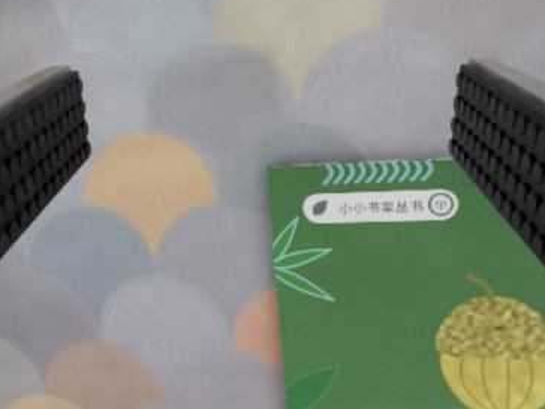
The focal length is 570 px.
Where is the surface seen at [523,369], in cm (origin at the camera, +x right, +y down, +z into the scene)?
(9.4, 6.2, 22.4)

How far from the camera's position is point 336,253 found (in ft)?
0.740

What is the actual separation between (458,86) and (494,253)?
0.376 feet

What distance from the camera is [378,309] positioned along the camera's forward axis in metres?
0.229

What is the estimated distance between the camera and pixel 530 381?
22.5cm

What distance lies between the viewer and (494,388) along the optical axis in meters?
0.228

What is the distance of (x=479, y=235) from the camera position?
0.214 meters

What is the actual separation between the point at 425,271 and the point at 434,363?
0.038m

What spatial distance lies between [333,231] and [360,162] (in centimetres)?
2.9

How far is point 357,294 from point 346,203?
37 mm

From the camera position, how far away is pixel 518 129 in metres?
0.089

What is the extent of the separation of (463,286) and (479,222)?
1.01 inches

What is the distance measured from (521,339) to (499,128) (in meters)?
0.147

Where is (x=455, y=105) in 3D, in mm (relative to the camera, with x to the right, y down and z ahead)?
(38, -21, 119)

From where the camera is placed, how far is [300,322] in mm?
236

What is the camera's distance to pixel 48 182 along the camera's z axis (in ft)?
0.342

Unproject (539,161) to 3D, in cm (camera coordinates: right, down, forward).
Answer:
(3.9, -0.7, 8.5)

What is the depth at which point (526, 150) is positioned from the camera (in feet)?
0.294
